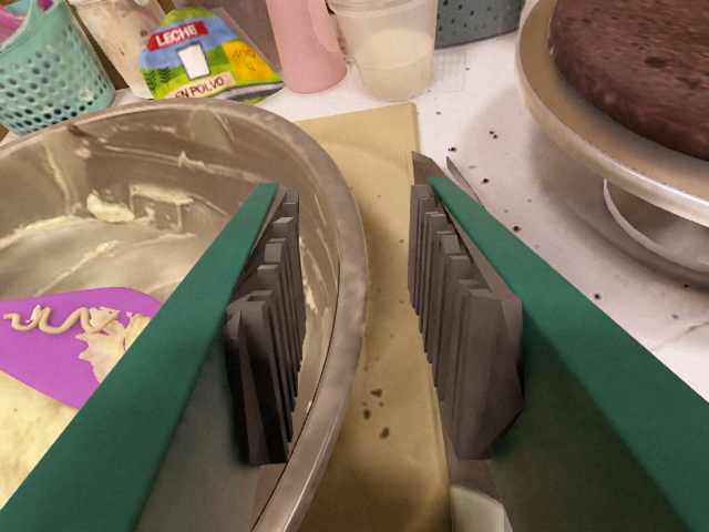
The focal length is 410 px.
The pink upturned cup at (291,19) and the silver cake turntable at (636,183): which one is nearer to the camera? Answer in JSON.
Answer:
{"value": "silver cake turntable"}
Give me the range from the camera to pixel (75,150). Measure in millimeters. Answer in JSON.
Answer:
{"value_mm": 298}
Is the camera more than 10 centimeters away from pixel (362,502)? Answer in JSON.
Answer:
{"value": true}
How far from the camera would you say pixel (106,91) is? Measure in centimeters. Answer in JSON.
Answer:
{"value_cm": 57.5}
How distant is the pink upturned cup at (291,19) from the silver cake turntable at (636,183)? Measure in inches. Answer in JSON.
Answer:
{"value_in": 15.6}
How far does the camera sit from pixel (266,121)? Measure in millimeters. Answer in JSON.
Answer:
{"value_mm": 234}
